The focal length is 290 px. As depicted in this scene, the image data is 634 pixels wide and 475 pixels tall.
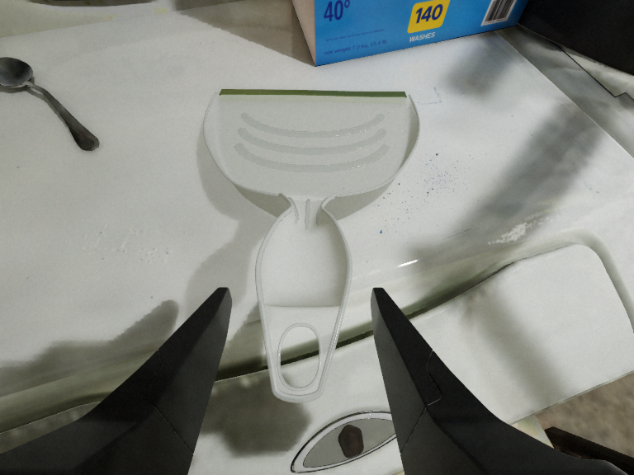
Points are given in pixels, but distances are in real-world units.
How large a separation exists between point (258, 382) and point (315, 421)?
5.5 cm

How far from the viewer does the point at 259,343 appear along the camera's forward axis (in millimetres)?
216

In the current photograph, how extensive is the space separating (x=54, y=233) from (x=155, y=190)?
0.083 m

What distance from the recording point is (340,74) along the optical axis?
33.2cm

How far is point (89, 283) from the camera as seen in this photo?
0.214 metres

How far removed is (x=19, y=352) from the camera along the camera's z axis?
193mm

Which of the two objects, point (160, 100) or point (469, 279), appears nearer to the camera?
point (469, 279)

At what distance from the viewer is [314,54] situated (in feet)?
1.066

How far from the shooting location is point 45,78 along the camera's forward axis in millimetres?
325

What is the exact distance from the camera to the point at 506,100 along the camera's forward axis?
31.3cm

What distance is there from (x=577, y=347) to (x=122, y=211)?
410mm

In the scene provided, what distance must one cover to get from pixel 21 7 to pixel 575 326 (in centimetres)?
69.0

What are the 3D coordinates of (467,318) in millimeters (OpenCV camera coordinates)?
(120, 65, 228)

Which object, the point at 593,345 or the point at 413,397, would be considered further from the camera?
the point at 593,345

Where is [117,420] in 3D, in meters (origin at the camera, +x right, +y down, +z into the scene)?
(-0.048, 0.044, 0.069)

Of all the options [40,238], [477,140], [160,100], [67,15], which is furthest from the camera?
[67,15]

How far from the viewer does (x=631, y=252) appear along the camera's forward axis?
0.854 ft
